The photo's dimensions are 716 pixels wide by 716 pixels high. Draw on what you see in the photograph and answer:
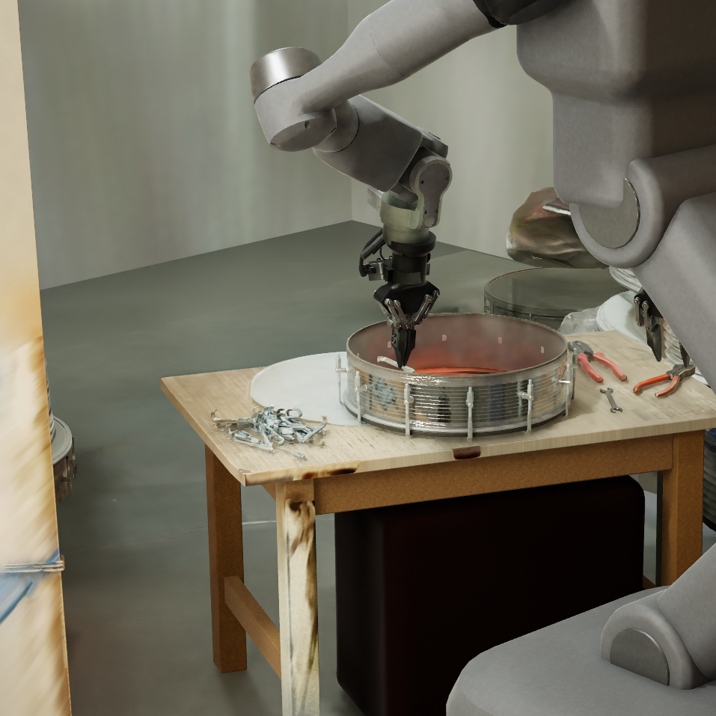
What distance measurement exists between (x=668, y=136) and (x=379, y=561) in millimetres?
792

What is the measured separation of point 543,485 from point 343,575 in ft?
1.164

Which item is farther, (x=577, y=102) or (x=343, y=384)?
(x=343, y=384)

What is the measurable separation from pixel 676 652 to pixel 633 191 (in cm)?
57.5

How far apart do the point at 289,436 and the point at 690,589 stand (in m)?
0.637

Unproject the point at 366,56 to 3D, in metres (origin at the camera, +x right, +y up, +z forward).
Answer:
(0.010, 0.355, 2.973)

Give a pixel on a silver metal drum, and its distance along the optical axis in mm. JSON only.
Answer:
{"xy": [522, 381], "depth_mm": 3436}

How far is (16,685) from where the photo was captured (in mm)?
3257

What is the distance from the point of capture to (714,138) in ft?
10.054

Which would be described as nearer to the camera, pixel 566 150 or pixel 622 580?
pixel 566 150

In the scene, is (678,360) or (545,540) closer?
(545,540)

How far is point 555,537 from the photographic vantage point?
3.490 m

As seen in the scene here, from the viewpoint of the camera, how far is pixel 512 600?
349.8 centimetres

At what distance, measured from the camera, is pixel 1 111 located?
3.010m

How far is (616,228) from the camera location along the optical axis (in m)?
3.025

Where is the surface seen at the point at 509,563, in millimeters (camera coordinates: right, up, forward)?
(209, -284, 3480)

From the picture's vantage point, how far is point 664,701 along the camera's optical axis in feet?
10.099

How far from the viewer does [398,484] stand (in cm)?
341.2
